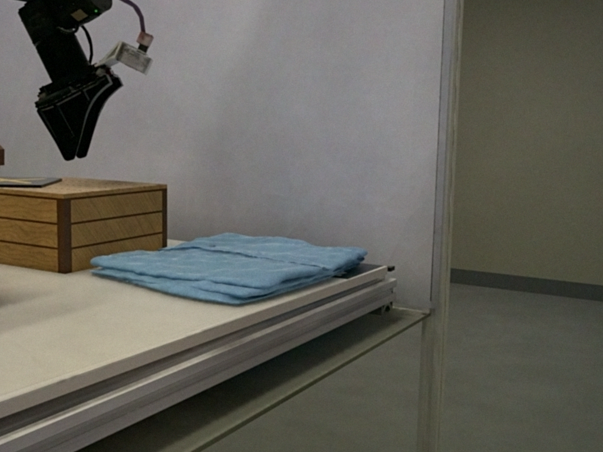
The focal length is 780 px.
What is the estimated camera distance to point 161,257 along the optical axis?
99.5cm

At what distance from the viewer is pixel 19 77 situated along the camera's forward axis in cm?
149.8

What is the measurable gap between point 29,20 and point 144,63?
16.0 centimetres

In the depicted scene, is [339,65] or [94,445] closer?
[94,445]

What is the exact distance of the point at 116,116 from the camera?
54.67 inches

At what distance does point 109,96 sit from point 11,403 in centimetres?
65.0

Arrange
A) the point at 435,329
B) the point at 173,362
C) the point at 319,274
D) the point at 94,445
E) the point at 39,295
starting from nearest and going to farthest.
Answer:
the point at 94,445 < the point at 173,362 < the point at 39,295 < the point at 319,274 < the point at 435,329

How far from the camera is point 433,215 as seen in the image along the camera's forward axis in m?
1.118

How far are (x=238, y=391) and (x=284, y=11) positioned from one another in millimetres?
649

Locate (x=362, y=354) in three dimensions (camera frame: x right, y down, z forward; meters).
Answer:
(0.074, 0.155, 0.938)

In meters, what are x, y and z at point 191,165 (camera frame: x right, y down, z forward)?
(-0.187, -0.102, 1.320)

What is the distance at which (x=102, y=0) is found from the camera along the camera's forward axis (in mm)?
1016

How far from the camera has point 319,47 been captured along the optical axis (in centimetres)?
117.9

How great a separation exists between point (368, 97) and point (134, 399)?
2.174 feet

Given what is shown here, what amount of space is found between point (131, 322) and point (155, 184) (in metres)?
0.411

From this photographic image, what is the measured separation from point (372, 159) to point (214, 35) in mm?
343

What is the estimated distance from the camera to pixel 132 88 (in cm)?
136.4

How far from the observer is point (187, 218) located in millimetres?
1336

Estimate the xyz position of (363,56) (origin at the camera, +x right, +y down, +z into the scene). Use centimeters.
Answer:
(9.1, -24.8, 114.6)

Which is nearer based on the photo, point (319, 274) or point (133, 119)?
point (319, 274)

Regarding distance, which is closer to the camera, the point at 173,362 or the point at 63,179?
the point at 173,362

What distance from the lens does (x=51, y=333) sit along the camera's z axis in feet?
2.298

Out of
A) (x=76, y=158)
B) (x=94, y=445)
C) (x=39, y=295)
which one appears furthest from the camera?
(x=76, y=158)
